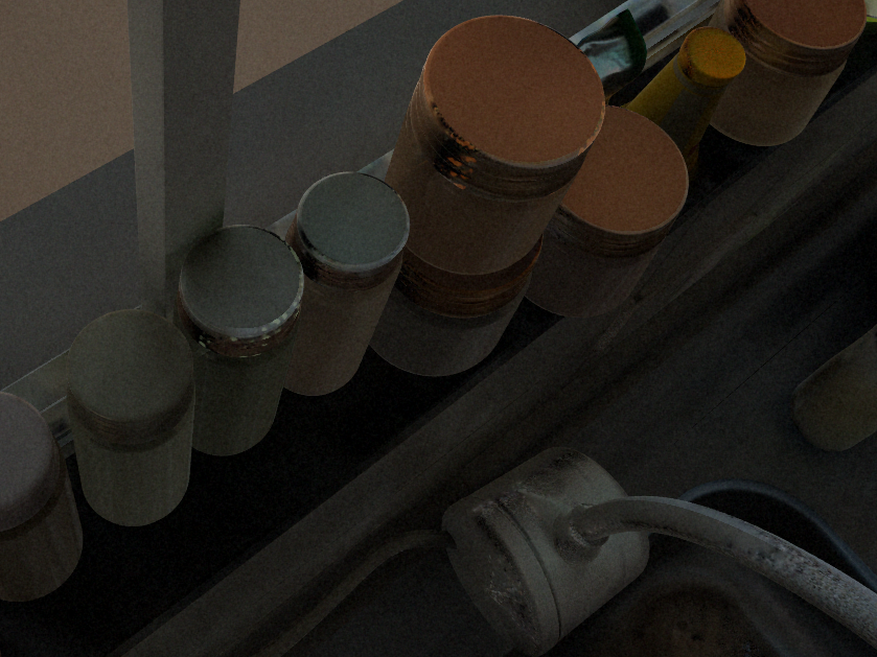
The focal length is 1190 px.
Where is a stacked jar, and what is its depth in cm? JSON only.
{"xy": [511, 173], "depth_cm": 38.8}
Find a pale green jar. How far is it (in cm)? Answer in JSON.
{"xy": [149, 397], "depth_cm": 36.8}
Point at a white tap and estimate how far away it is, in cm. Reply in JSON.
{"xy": [554, 525], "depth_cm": 67.2}
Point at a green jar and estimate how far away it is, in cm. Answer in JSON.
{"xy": [240, 401], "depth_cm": 42.8}
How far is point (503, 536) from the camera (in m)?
0.667
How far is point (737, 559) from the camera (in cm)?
52.9
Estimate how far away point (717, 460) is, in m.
0.905
